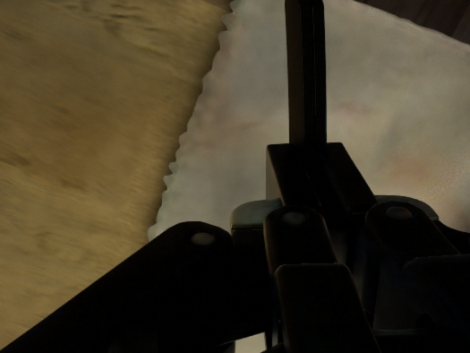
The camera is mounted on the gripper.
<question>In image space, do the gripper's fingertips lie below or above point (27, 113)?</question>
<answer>below</answer>
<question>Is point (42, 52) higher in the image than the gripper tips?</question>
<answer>yes</answer>
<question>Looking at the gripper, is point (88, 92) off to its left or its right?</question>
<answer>left</answer>
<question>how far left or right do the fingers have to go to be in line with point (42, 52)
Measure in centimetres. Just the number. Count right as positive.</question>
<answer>-8</answer>
